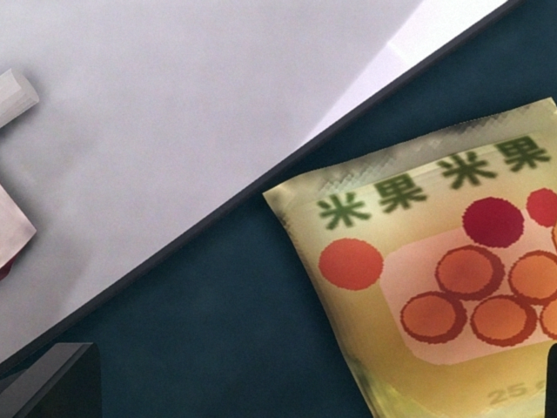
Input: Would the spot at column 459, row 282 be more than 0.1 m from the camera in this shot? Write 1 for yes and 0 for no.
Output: 1
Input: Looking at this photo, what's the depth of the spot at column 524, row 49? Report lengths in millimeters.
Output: Maybe 181 mm.
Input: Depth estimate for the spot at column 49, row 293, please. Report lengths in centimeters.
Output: Around 18.1 cm.
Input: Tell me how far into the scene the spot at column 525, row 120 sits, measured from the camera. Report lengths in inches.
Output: It's roughly 6.7 in from the lens.
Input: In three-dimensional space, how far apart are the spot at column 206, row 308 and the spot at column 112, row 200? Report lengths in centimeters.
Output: About 4.6 cm apart.
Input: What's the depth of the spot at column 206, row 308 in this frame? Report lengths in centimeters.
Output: Roughly 18.7 cm from the viewpoint.
